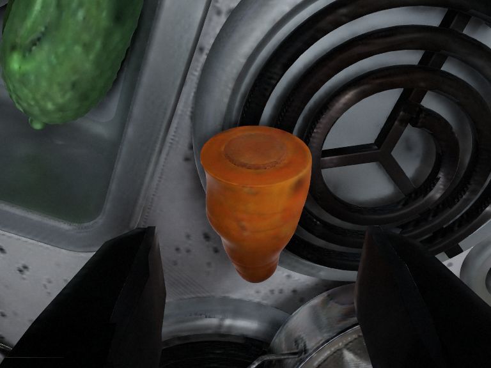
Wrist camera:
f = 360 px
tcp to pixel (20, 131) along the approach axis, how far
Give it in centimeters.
11 centimeters.

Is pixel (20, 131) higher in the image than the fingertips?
Yes.

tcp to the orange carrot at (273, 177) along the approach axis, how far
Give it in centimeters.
1 centimeter.

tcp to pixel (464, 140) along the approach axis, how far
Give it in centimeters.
5 centimeters.

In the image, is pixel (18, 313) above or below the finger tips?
Pixel (18, 313) appears below the finger tips in the image.

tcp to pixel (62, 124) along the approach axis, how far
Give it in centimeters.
12 centimeters.

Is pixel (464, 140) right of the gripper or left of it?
Right.

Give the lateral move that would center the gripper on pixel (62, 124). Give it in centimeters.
11 centimeters left.

